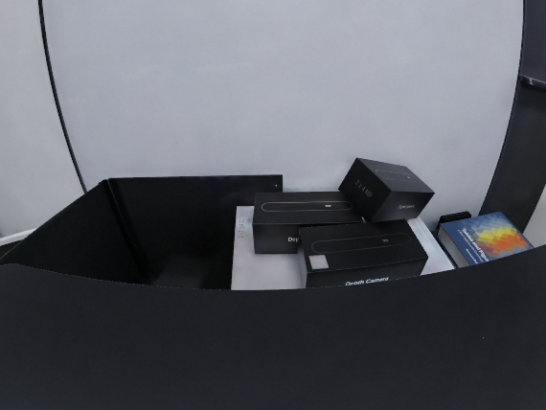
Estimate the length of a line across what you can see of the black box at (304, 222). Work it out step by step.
True size ≈ 19.5 cm
Edge pixels: (252, 224), (362, 220)
Apparent size = √((362 - 252)² + (224 - 220)²) = 110 px
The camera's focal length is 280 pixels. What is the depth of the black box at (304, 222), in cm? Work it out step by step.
Depth = focal length · true size / apparent size = 280 · 19.5 / 110 = 49.6 cm
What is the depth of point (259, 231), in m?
0.481
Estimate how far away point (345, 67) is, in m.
0.504
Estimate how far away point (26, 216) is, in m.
0.820
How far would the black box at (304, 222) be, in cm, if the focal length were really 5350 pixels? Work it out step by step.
Depth = focal length · true size / apparent size = 5350 · 19.5 / 110 = 948.4 cm
